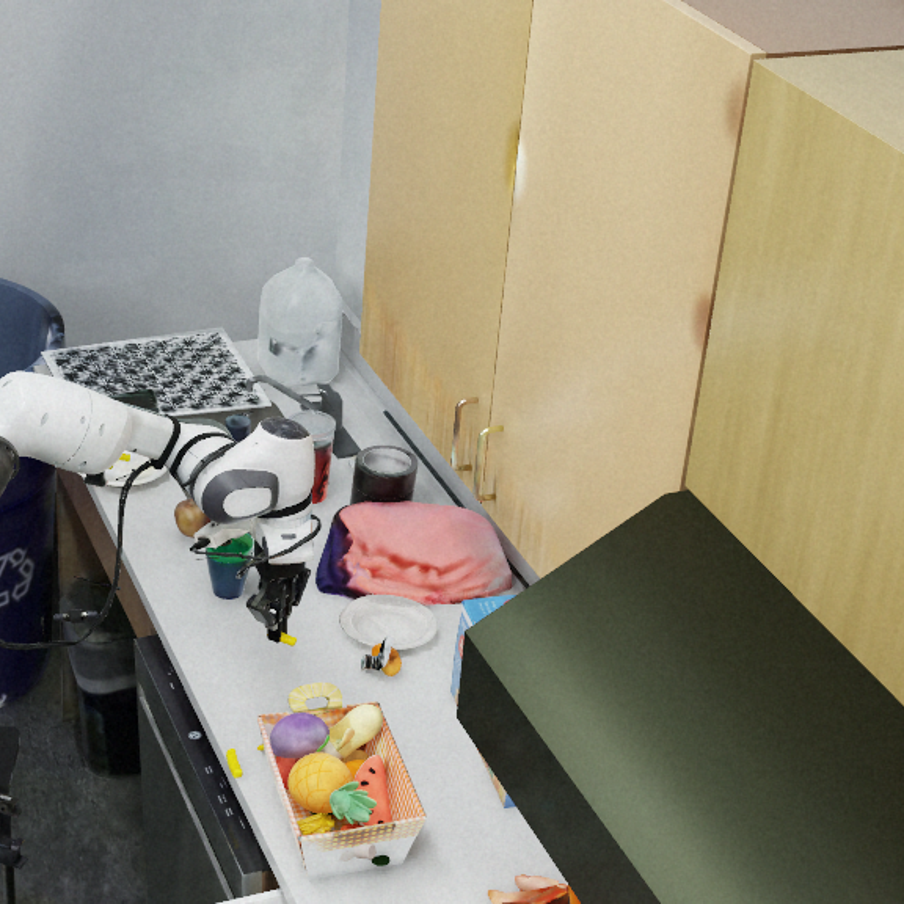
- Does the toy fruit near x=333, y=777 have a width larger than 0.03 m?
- Yes.
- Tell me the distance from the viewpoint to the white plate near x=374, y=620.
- 3.12 m.
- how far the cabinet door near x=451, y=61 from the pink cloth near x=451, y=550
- 1.06 m.
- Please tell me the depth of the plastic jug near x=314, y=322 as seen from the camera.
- 3.73 m.
